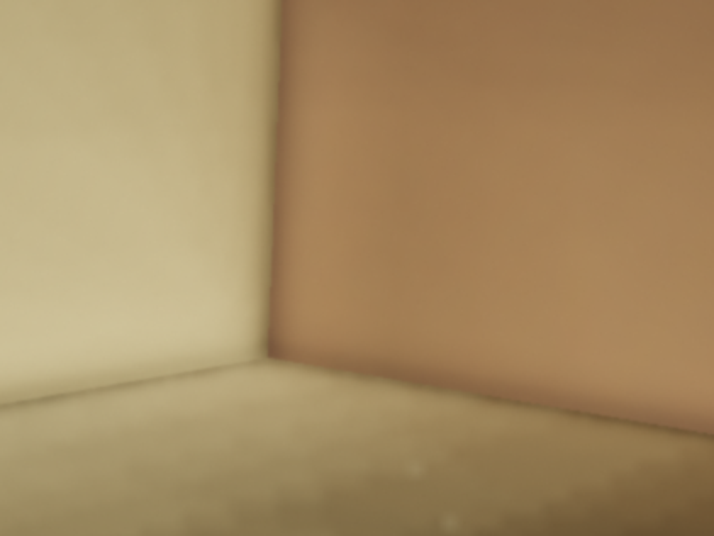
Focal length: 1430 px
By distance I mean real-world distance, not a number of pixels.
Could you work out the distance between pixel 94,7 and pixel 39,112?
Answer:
approx 30 millimetres
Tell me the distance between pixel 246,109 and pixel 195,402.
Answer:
90 millimetres
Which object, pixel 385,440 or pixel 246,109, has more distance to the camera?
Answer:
Pixel 246,109 is the farther one.
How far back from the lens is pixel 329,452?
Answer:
Around 295 millimetres.
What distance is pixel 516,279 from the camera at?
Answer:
355 millimetres from the camera.
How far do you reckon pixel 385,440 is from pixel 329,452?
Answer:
About 17 millimetres.
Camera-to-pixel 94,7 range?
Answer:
341 millimetres or so.
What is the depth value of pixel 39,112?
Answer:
331 millimetres from the camera.
